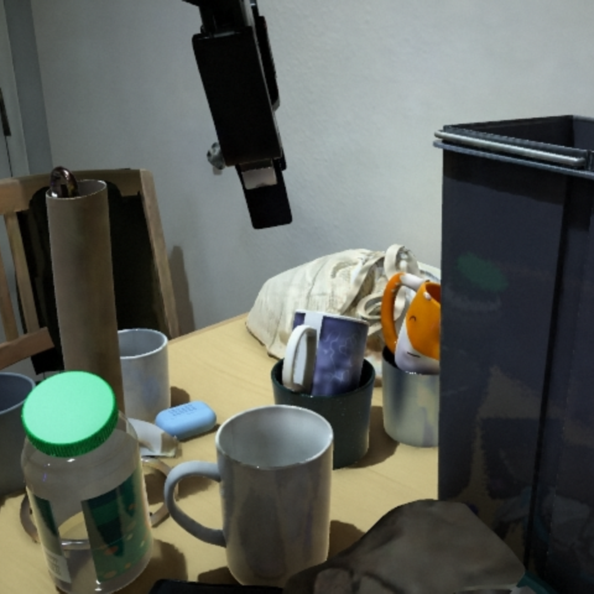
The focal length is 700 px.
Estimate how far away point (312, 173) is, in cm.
142.9
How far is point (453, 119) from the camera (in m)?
1.178
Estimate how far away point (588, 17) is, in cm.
99.1
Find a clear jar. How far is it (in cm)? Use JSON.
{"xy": [69, 509], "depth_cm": 48.1}
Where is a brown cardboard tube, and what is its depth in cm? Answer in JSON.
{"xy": [94, 286], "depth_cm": 54.9}
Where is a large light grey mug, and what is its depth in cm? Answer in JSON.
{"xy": [259, 459], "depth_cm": 58.1}
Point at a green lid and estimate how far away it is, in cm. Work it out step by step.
Location: (50, 410)
Opposite edges: (56, 374), (83, 454)
Size in the image = sqrt((83 - 56)^2 + (454 - 374)^2) = 84 px
True size: about 6.1 cm
Distance = focal length * true size / size in the image = 700 * 6.1 / 84 = 50.8 cm
